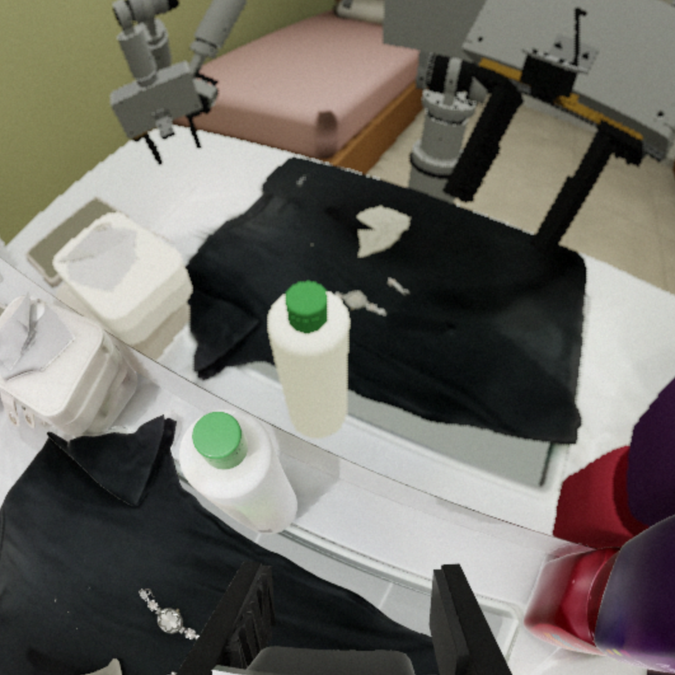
1. Checking: how far is the white case at (x=48, y=389) from my camera right now?
A: 0.128 meters
B: 0.371 meters
C: 0.218 meters
B
2. Of the purple container at (x=665, y=591) and the white hair cream bottle at (x=265, y=505), which lies nearer to the camera?
A: the white hair cream bottle
B: the purple container
B
3. The point at (x=565, y=211) from the red container at (x=557, y=623), distance?
A: 0.343 meters
B: 0.797 meters
C: 0.523 meters
D: 0.225 meters
A
4. The red container at (x=557, y=623) or the point at (x=233, y=642), which one's closer?
A: the point at (x=233, y=642)
B: the red container at (x=557, y=623)
A
5. Pick the nearer of the point at (x=565, y=211) and the point at (x=591, y=125).
A: the point at (x=565, y=211)
B: the point at (x=591, y=125)
B
